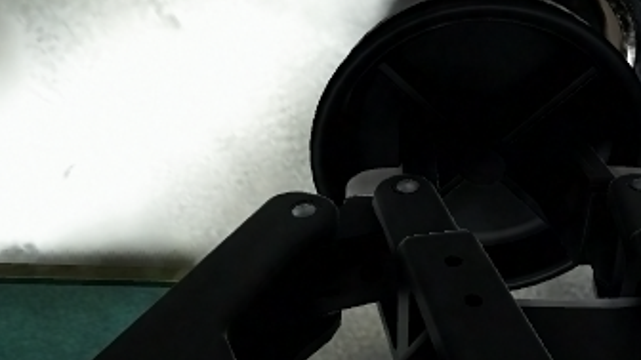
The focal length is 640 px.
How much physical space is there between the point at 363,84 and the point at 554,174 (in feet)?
0.169

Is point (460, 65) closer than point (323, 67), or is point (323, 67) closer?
point (460, 65)

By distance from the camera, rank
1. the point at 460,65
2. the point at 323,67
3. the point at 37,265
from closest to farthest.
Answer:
the point at 460,65 → the point at 323,67 → the point at 37,265

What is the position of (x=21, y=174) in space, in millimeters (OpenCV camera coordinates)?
(-96, -2, 221)

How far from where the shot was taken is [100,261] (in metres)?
0.237

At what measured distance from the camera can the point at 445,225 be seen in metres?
0.106

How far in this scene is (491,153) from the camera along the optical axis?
0.152m

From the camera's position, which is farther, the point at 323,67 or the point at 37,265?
the point at 37,265

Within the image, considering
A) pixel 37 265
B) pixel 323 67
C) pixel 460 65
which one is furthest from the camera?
pixel 37 265

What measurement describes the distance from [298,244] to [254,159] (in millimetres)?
112

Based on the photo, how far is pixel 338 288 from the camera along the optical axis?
0.119m

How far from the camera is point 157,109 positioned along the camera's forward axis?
208mm

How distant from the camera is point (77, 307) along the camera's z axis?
0.746ft

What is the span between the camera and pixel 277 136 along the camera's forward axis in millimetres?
212

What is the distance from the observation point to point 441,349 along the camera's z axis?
0.261 feet

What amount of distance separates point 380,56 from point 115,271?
0.133m

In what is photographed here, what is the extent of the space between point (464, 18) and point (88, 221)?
15.1 cm

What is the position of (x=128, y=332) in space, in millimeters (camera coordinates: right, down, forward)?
(-25, 20, 89)

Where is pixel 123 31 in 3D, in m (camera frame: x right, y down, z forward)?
(-0.058, -0.044, 0.197)

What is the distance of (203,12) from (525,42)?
9.5 cm

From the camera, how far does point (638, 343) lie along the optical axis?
0.278 ft

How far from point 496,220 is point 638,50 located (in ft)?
0.305
